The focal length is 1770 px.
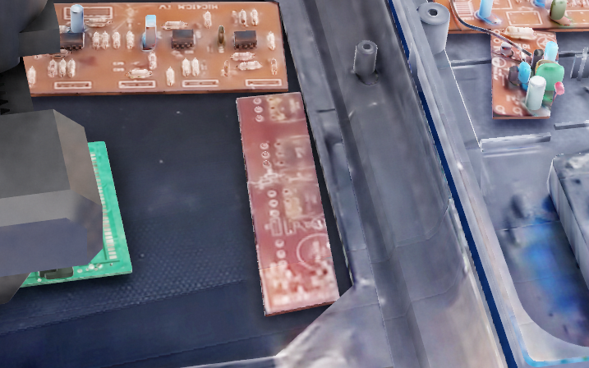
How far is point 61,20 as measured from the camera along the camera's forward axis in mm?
715

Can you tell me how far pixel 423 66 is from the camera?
655 millimetres

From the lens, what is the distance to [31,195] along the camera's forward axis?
1.645ft

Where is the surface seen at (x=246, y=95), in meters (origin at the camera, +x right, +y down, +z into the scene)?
(-0.019, -0.035, 0.695)

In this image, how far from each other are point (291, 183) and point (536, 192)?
9.3 cm

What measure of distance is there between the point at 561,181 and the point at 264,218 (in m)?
0.111

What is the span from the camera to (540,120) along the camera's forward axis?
69.5 centimetres

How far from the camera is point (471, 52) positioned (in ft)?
2.364

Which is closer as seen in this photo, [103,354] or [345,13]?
[103,354]

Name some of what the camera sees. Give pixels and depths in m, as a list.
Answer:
- long brown circuit board [116, 51]: 0.705 m
- narrow red brown circuit board [286, 256]: 0.635 m

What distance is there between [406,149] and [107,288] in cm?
13.1

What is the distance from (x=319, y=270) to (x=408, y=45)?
0.121 metres

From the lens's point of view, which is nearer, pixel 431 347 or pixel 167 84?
pixel 431 347

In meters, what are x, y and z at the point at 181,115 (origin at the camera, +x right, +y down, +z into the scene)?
(-0.044, -0.027, 0.685)

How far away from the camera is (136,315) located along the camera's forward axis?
2.016 ft

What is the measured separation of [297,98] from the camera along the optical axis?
692 mm

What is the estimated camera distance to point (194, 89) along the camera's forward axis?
693 mm
